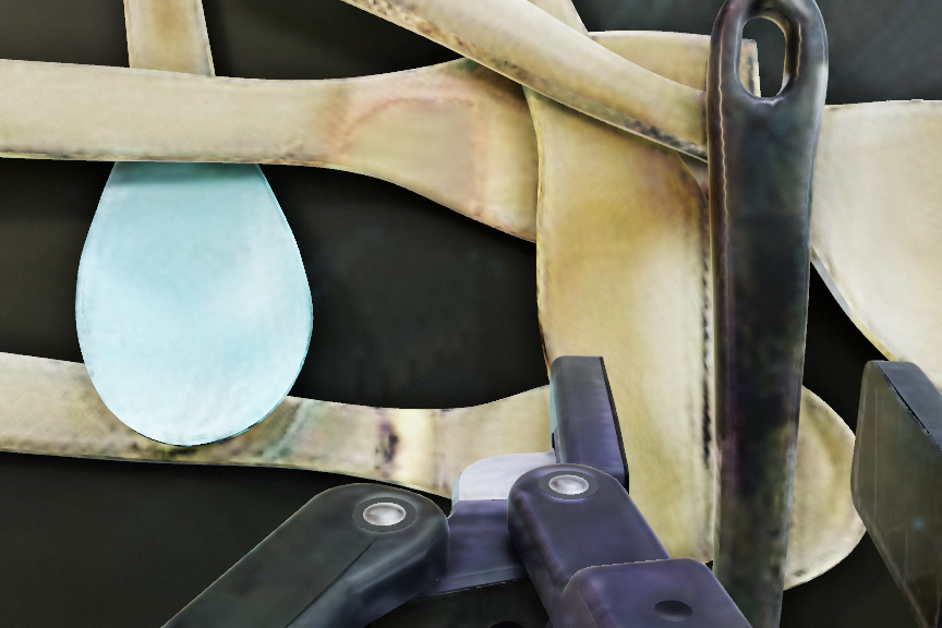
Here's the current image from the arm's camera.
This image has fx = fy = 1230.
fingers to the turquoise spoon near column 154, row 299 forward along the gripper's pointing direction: 5.6 inches
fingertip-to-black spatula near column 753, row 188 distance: 5.8 inches
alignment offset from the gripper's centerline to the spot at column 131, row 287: left: 5.0 inches and down: 1.1 inches
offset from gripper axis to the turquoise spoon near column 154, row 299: left: 4.7 inches and down: 1.2 inches
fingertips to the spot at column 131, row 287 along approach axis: 5.6 inches
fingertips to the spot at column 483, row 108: 6.9 inches
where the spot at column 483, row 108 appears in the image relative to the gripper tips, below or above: above
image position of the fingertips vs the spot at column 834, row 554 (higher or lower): higher
